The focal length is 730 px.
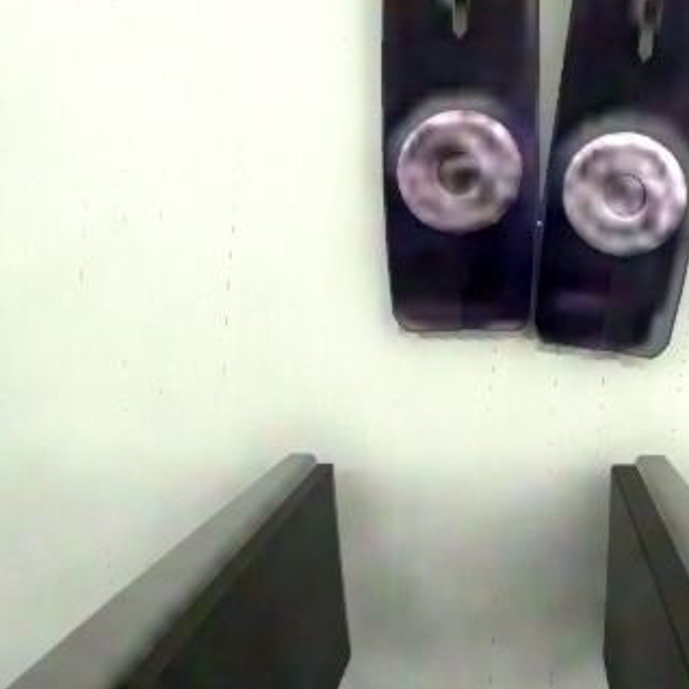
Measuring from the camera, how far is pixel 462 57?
0.275 feet

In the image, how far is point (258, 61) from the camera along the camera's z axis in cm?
9.7

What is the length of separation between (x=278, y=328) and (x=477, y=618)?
5.0 cm

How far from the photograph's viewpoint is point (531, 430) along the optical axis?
94 millimetres

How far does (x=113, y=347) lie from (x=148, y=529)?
2.8cm

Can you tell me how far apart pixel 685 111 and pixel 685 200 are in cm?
1.1

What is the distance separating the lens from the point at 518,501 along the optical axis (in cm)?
9.6

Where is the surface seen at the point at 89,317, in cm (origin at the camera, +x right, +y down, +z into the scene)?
(-3.9, -0.4, 10.8)

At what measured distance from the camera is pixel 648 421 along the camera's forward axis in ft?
0.295

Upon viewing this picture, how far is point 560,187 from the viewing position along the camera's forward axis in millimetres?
84

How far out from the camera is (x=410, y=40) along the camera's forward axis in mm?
85

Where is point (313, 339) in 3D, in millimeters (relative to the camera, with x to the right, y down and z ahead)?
(-4, -1, 100)

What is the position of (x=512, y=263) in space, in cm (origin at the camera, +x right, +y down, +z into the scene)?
(2.0, -1.0, 8.7)

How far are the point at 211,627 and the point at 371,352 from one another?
0.051m

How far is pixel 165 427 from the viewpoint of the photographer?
0.107m

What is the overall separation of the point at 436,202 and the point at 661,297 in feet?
0.098

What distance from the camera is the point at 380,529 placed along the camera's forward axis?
10.1 centimetres

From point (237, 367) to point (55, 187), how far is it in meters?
0.041
